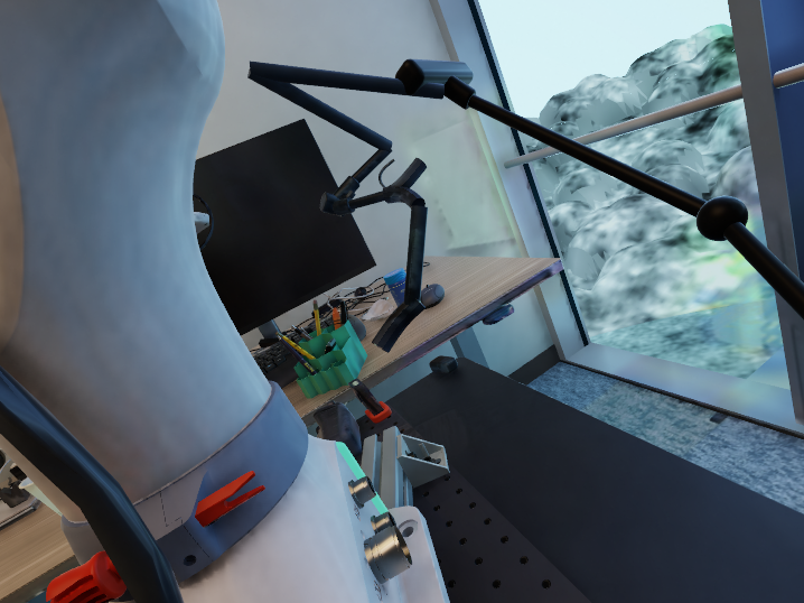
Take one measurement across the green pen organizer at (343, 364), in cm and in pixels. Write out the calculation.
Physical span: about 13.5 cm
Edge pixels: (295, 370), (362, 346)
Span in pixels = sqrt((362 - 295)^2 + (370 - 346)^2) = 71 px
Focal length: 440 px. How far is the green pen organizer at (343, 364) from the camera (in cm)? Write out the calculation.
Distance from the camera = focal length * physical span / span in pixels = 440 * 13.5 / 71 = 83.7 cm
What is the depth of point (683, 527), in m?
0.30
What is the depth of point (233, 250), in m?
1.11
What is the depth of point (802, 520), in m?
0.28
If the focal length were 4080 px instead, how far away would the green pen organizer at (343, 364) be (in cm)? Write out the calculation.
Distance from the camera = focal length * physical span / span in pixels = 4080 * 13.5 / 71 = 775.8 cm
